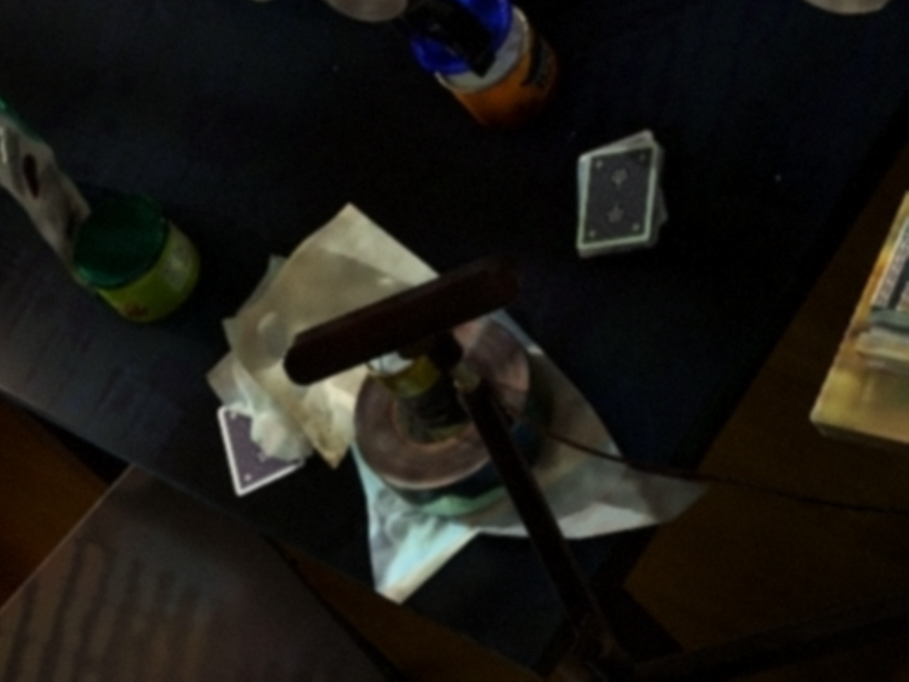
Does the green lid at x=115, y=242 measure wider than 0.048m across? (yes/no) yes
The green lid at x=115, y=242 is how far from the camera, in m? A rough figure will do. 4.5
